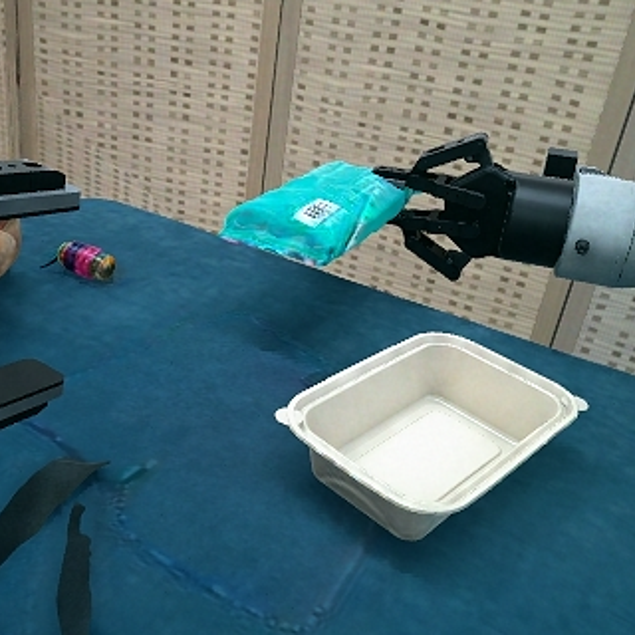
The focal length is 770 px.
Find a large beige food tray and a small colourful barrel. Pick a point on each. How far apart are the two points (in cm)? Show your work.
Large beige food tray: at (395, 409), depth: about 55.7 cm
Small colourful barrel: at (100, 262), depth: about 68.3 cm
Gap across the image: about 26.6 cm
Depth gap = 68.3 - 55.7 = 12.6 cm
Total distance = sqrt(gap across the image^2 + depth gap^2) = sqrt(26.6^2 + 12.6^2) = 29.4 cm
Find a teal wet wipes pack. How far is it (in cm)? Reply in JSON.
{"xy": [346, 193], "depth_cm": 63.2}
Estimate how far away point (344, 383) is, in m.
0.52
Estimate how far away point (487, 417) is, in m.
0.56
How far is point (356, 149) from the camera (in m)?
1.12
